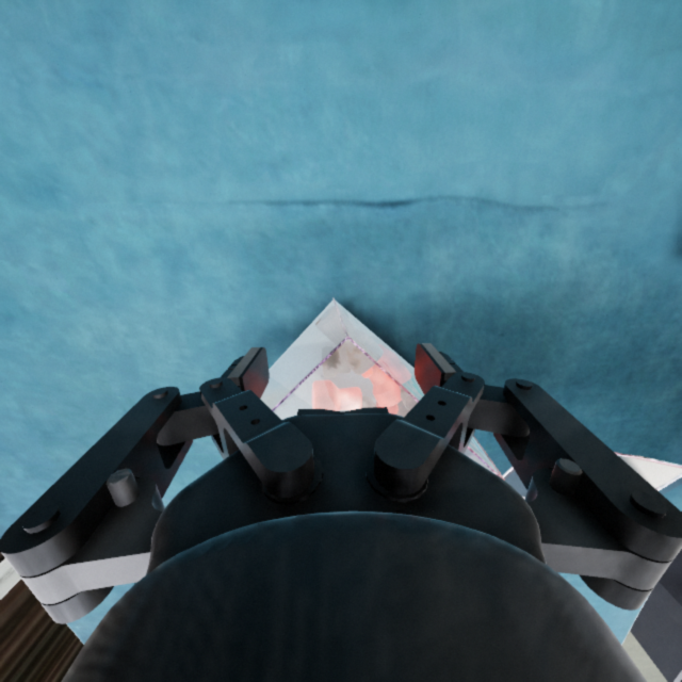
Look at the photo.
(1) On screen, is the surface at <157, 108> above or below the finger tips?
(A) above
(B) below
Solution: A
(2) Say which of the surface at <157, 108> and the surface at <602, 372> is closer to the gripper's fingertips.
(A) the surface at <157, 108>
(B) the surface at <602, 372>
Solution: A
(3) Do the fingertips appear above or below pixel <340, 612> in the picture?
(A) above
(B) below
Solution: A
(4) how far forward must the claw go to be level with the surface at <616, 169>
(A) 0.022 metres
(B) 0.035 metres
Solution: B
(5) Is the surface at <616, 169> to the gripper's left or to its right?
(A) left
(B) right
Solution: B
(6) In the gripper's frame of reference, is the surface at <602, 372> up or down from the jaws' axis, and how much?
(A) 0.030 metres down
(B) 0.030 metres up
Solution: A
